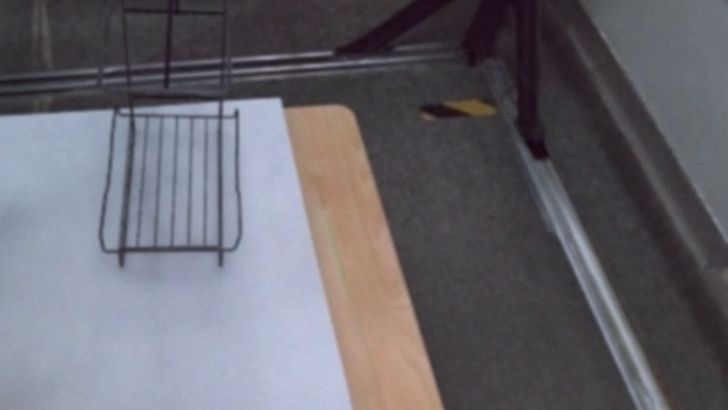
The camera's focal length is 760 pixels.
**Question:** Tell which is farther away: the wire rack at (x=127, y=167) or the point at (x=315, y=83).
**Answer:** Looking at the wire rack at (x=127, y=167) and the point at (x=315, y=83), the one further back is the point at (x=315, y=83).

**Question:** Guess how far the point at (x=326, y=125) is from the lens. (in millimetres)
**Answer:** The camera sees the point at (x=326, y=125) at a depth of 999 mm.

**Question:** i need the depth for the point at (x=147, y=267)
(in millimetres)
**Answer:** The distance from the camera to the point at (x=147, y=267) comes out to 809 mm.

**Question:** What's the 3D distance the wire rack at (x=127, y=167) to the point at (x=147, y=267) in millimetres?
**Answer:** From the wire rack at (x=127, y=167) to the point at (x=147, y=267) it is 120 mm.

